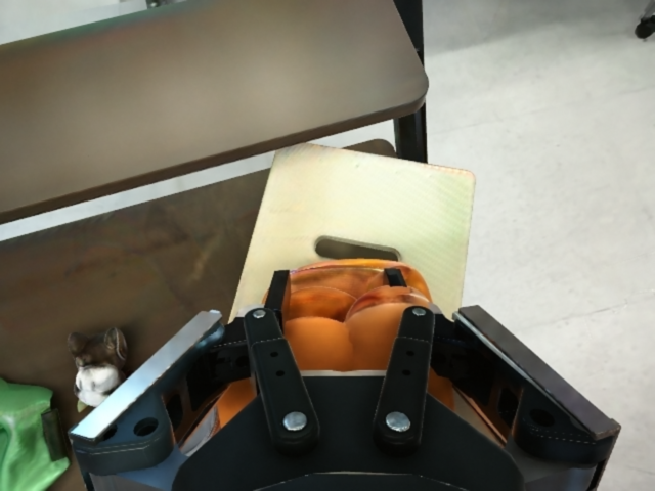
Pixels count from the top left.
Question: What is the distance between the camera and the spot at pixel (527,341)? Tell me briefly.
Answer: Looks like 1.055 m.

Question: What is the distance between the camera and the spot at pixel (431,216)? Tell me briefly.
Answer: Looks like 0.285 m.

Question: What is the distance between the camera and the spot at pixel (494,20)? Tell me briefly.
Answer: Looks like 1.363 m.

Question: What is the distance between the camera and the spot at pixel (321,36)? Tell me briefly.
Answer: Looks like 0.315 m.

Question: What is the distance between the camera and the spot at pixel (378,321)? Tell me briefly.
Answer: Looks like 0.158 m.

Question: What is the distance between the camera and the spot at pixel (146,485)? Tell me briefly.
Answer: Looks like 0.100 m.

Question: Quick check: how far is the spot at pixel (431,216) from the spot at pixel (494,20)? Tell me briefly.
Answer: 1.389 m

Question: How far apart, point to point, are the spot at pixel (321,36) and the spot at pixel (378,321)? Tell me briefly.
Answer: The distance is about 0.248 m.

